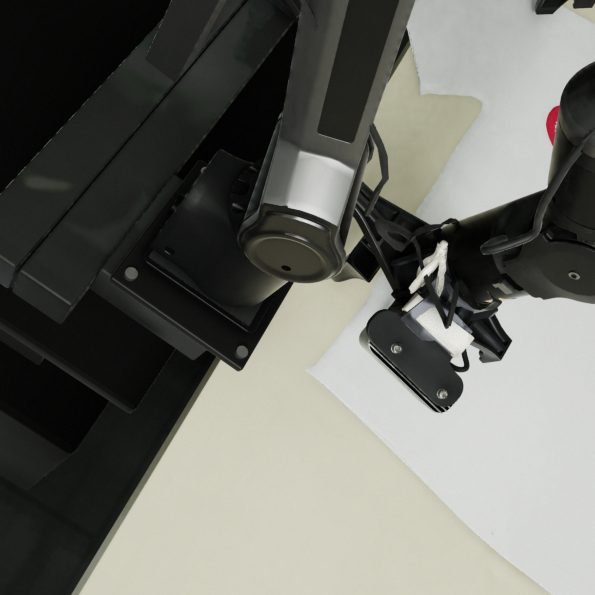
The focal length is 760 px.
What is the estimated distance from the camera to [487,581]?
592mm

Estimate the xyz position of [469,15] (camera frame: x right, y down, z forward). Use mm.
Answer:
(183, -299, 805)

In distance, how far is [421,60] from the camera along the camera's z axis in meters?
0.749

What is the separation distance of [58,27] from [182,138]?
1.573 ft

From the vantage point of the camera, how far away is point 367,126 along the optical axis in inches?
14.06

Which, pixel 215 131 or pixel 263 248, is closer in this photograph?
pixel 263 248

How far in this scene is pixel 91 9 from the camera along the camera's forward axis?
3.269ft

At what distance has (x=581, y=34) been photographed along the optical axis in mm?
884

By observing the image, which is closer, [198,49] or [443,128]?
[198,49]

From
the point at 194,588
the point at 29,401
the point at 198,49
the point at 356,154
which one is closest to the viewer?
the point at 356,154

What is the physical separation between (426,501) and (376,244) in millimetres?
215

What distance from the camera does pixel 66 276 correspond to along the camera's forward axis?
0.519m

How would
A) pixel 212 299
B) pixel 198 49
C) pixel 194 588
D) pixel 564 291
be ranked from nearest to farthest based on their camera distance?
1. pixel 564 291
2. pixel 194 588
3. pixel 212 299
4. pixel 198 49

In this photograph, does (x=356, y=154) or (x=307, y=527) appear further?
(x=307, y=527)

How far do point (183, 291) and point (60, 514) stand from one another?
77.8 cm

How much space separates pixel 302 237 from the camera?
407 mm

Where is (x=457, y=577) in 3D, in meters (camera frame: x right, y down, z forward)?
(0.123, 0.215, 0.581)

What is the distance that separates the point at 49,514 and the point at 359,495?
0.760 m

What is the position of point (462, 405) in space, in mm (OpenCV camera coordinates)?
(138, 90, 634)

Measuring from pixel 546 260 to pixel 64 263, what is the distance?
0.316 m

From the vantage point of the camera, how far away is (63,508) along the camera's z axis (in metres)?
1.178

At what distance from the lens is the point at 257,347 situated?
0.570 meters

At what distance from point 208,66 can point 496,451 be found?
1.317 ft
